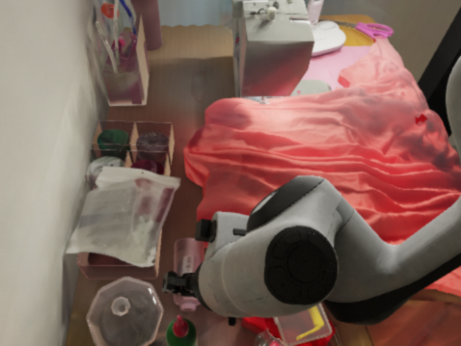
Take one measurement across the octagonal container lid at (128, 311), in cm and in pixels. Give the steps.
Physical size ≈ 11.7 cm
Edges: (88, 311), (162, 311)
Size in pixels = 162 - 88 = 74 px
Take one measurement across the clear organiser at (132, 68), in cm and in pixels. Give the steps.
Physical size ≈ 23.5 cm
Edges: (113, 4), (128, 105)
Size in pixels = √((128 - 113)² + (105 - 4)²) = 102 px
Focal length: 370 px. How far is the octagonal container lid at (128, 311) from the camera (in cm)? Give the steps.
Distance from the camera = focal length · physical size / size in pixels = 370 · 11.7 / 74 = 58.5 cm
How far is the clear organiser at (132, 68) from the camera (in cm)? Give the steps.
Distance from the camera = focal length · physical size / size in pixels = 370 · 23.5 / 102 = 85.2 cm
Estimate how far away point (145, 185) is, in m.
0.686
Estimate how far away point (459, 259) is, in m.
0.343
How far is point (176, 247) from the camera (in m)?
0.670
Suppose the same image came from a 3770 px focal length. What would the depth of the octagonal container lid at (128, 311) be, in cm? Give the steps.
Distance from the camera = focal length · physical size / size in pixels = 3770 · 11.7 / 74 = 596.1 cm
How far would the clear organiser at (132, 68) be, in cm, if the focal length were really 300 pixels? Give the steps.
Distance from the camera = focal length · physical size / size in pixels = 300 · 23.5 / 102 = 69.1 cm
